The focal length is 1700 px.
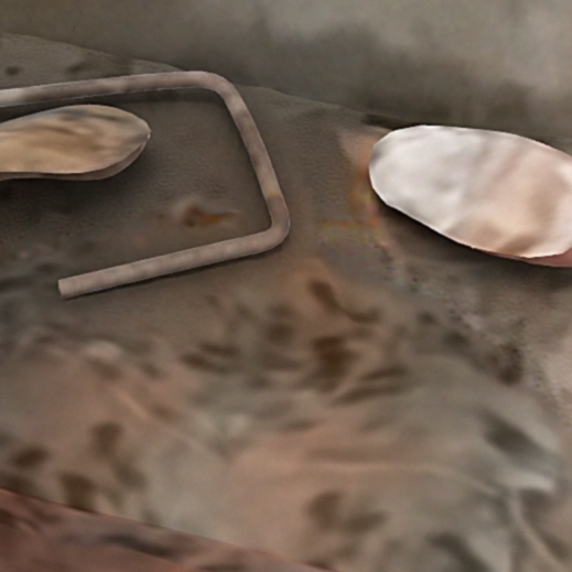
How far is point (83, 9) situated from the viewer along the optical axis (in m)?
0.524

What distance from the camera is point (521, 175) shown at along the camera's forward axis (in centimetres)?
47.5

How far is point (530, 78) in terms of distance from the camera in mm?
510

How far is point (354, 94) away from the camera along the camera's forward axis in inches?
20.54

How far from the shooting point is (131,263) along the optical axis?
1.542 ft

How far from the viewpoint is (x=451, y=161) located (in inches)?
19.15

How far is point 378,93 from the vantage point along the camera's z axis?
0.520m

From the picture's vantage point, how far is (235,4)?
20.06 inches
